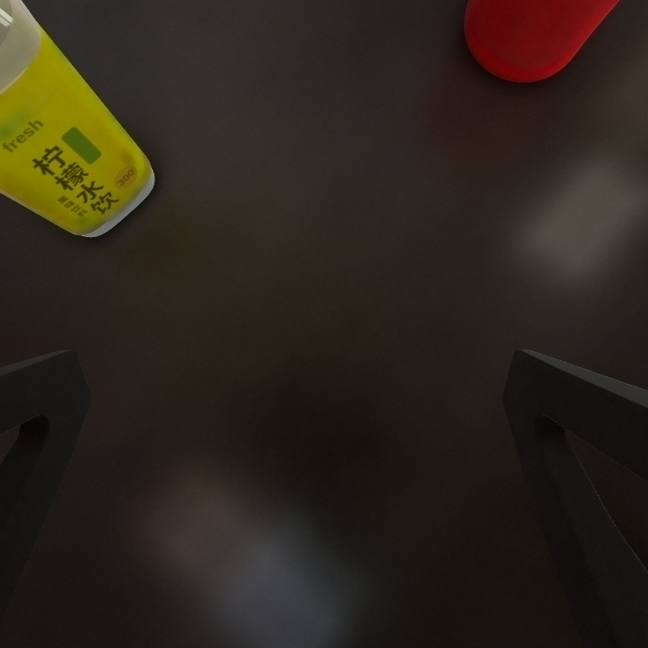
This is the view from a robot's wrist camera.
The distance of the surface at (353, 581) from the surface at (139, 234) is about 20.7 centimeters.
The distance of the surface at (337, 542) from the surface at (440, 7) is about 29.8 centimeters.
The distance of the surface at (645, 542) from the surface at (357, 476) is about 14.3 centimeters.
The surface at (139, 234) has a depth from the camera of 23.2 centimeters.
